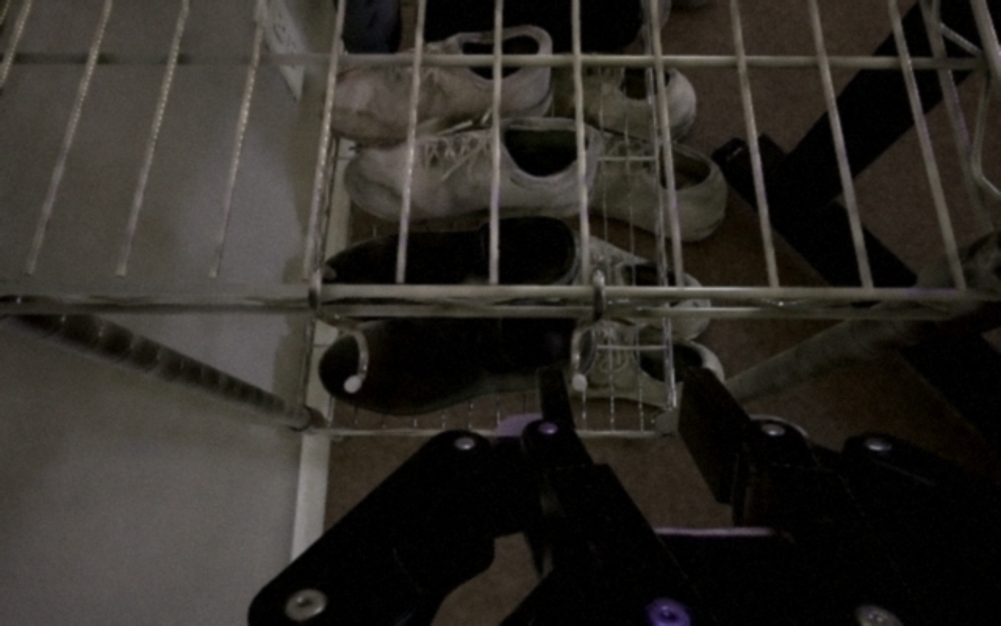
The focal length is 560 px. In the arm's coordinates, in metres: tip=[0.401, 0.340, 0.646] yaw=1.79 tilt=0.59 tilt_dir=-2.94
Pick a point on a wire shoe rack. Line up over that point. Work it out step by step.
Wire shoe rack: pixel (967, 271)
Going straight down, the gripper lands at: (532, 472)
Offset right in the image: about 0.120 m
Offset up in the image: about 0.044 m
Image right, in the arm's axes = (cos(yaw), sin(yaw)) = (cos(1.79), sin(1.79)) = (-0.217, 0.976)
Image up, in the arm's axes = (-sin(yaw), cos(yaw)) = (-0.976, -0.217)
Move = offset right * image right + offset up * image up = 0.120 * (-0.217, 0.976) + 0.044 * (-0.976, -0.217) = (-0.069, 0.108) m
Goal = tip + move = (0.401, 0.340) + (-0.069, 0.108) = (0.332, 0.448) m
Distance to move = sqrt((-0.069)^2 + 0.108^2) = 0.128 m
Lined up before moving (within 0.02 m)? 0.128 >= 0.02, so no
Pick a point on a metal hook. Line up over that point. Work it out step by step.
Metal hook: pixel (596, 269)
Going straight down, the gripper lands at: (532, 472)
Offset right in the image: about -0.005 m (measured in the arm's xy plane; from this camera angle, the point appears right of the landing spot)
Offset up in the image: about 0.041 m
Image right, in the arm's axes = (cos(yaw), sin(yaw)) = (cos(1.79), sin(1.79)) = (-0.217, 0.976)
Image up, in the arm's axes = (-sin(yaw), cos(yaw)) = (-0.976, -0.217)
Move = offset right * image right + offset up * image up = -0.005 * (-0.217, 0.976) + 0.041 * (-0.976, -0.217) = (-0.039, -0.014) m
Goal = tip + move = (0.401, 0.340) + (-0.039, -0.014) = (0.362, 0.326) m
Distance to move = sqrt((-0.039)^2 + (-0.014)^2) = 0.041 m
Lined up before moving (within 0.02 m)? 0.041 >= 0.02, so no
